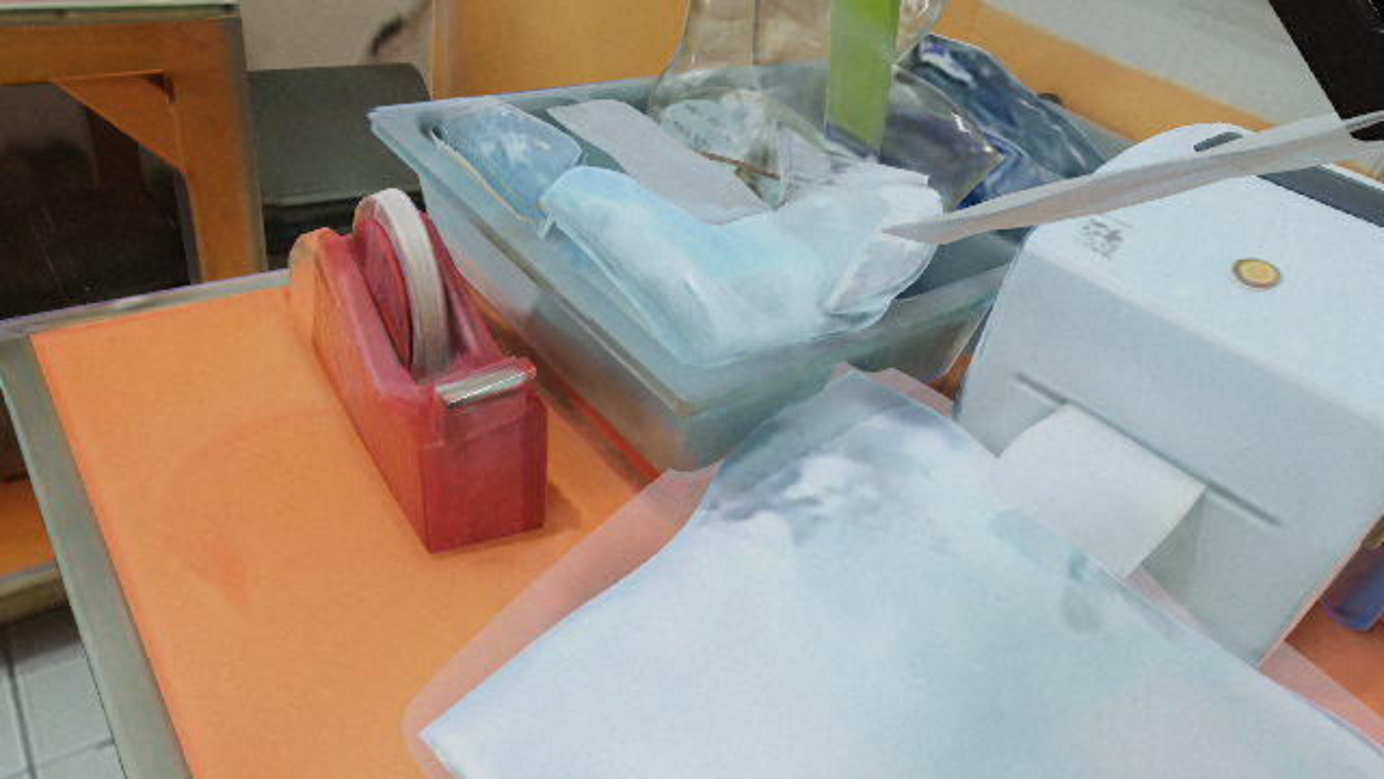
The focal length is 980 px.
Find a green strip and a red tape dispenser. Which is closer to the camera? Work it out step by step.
Green strip: at (857, 117), depth: about 47.2 cm
Red tape dispenser: at (463, 436), depth: about 38.6 cm
Depths: 38.6 < 47.2
Closer to the camera: red tape dispenser
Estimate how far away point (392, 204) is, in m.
0.432
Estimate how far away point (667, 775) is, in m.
0.330
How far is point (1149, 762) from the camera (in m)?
0.347
